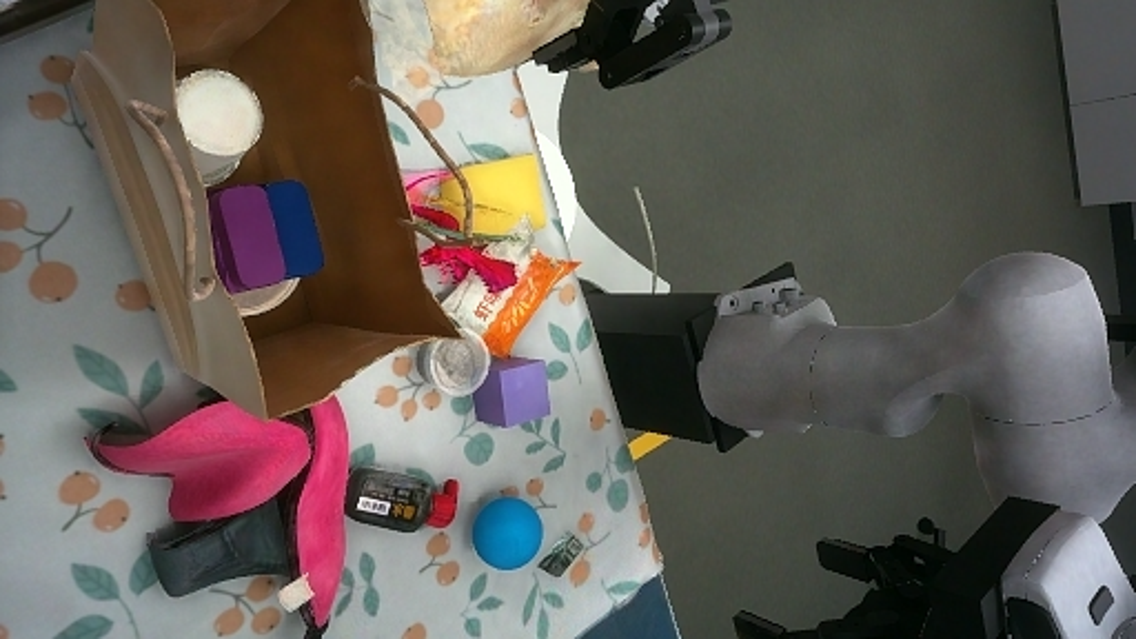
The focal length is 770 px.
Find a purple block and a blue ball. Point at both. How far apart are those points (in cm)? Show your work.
Purple block: pixel (502, 393), depth ≈ 67.0 cm
Blue ball: pixel (520, 540), depth ≈ 66.9 cm
Gap in the image plane ≈ 12.9 cm
Depth gap = 67.0 - 66.9 = 0.1 cm
Straight-line distance = sqrt(gap in the image plane^2 + depth gap^2) = sqrt(12.9^2 + 0.1^2) = 12.9 cm
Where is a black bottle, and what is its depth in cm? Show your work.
Location: (380, 495)
Edge pixels: (382, 528), (394, 472)
Span in pixels = sqrt((394 - 382)^2 + (528 - 472)^2) = 57 px
True span ≈ 4.5 cm
Depth = focal length * true span / span in pixels = 770 * 4.5 / 57 = 60.8 cm
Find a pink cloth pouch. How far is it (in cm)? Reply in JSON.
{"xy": [245, 529], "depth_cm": 54.9}
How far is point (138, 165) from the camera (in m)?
0.475
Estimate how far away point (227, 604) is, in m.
0.581
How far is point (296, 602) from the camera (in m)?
0.568
